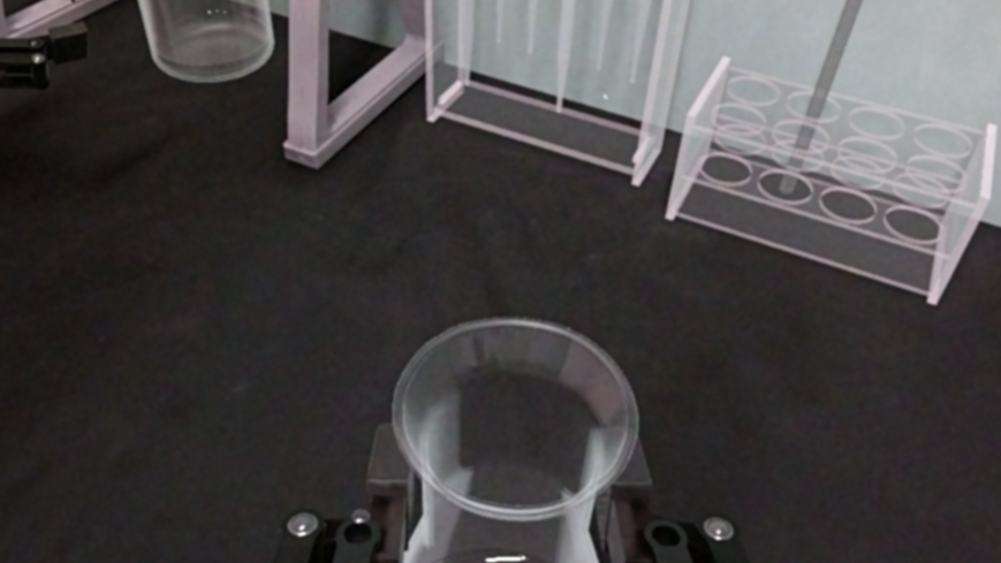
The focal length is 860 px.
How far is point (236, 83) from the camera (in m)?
0.626
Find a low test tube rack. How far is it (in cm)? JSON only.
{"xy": [930, 245], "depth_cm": 46.1}
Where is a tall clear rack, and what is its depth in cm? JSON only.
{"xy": [607, 147], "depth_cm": 56.0}
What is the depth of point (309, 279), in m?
0.473
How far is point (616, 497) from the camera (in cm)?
16.6
